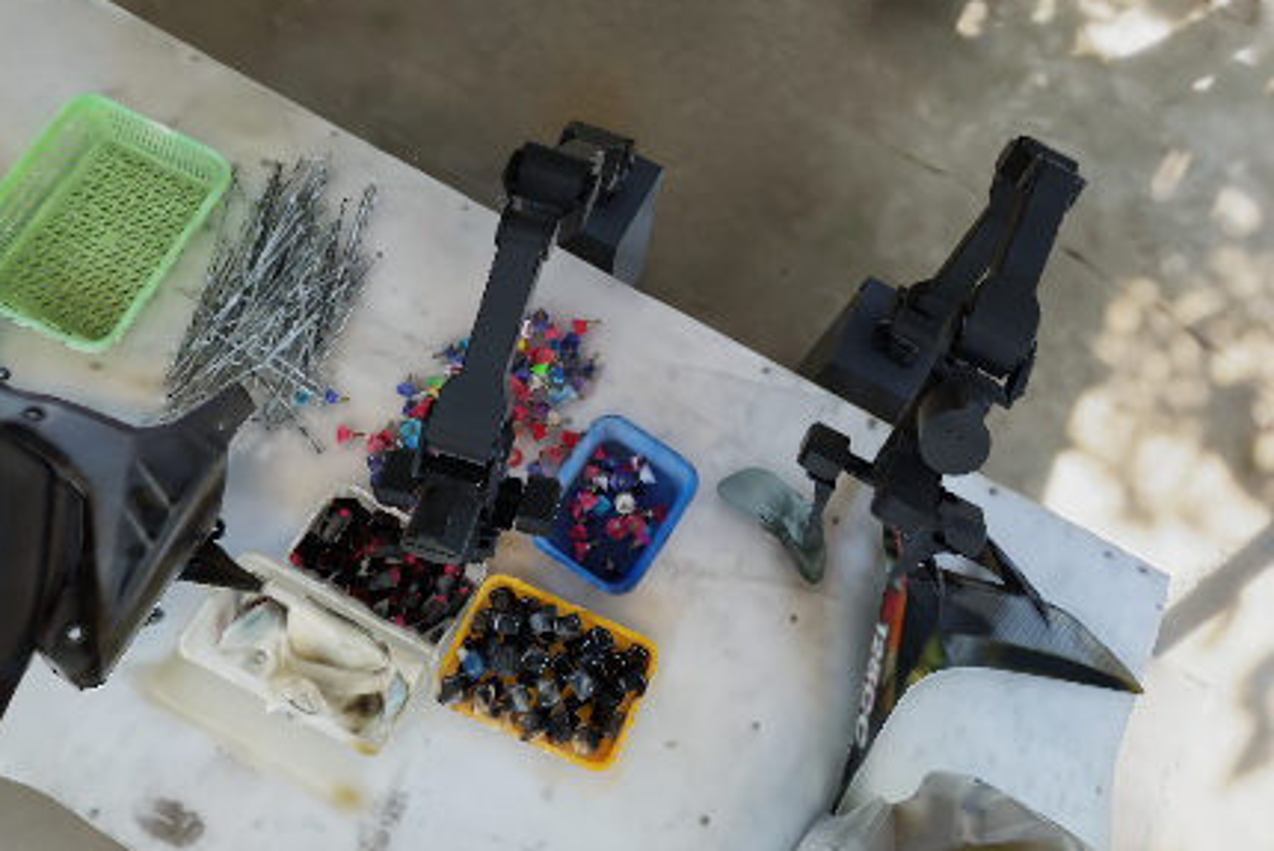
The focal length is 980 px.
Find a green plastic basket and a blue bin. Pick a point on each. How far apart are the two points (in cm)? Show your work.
Green plastic basket: at (96, 120), depth ≈ 114.7 cm
Blue bin: at (605, 428), depth ≈ 117.6 cm
Offset in the image plane ≈ 69.7 cm
Depth offset = 117.6 − 114.7 = 2.9 cm
Total distance = √(offset in the image plane² + depth offset²) = √(69.7² + 2.9²) = 69.8 cm
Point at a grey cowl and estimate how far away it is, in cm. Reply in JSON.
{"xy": [955, 849], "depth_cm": 81.5}
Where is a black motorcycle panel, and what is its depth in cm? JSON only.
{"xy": [128, 469], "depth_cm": 98.6}
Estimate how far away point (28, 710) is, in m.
1.000
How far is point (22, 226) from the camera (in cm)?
113.8
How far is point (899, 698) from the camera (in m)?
1.142
